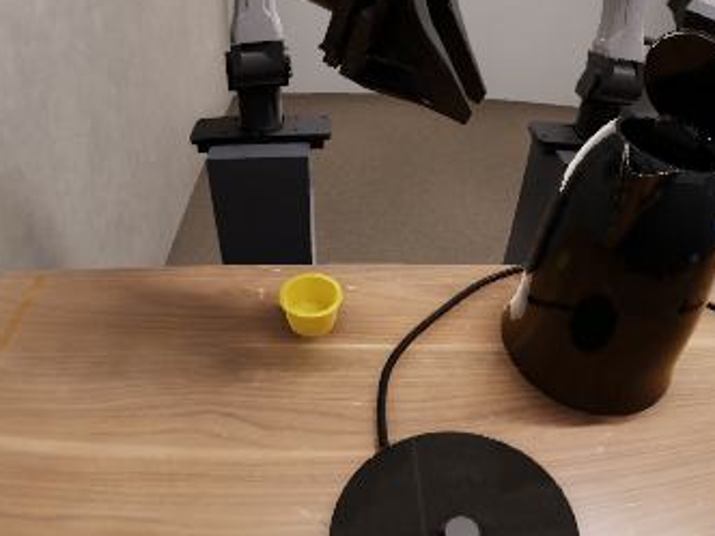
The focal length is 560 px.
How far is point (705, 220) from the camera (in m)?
0.32
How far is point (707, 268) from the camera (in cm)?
34.0
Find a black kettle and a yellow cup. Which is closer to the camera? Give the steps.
Black kettle: pixel (619, 233), depth ≈ 34.0 cm
Yellow cup: pixel (309, 311), depth ≈ 50.2 cm
Comparison: 34.0 < 50.2
Answer: black kettle
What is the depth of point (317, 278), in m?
0.49
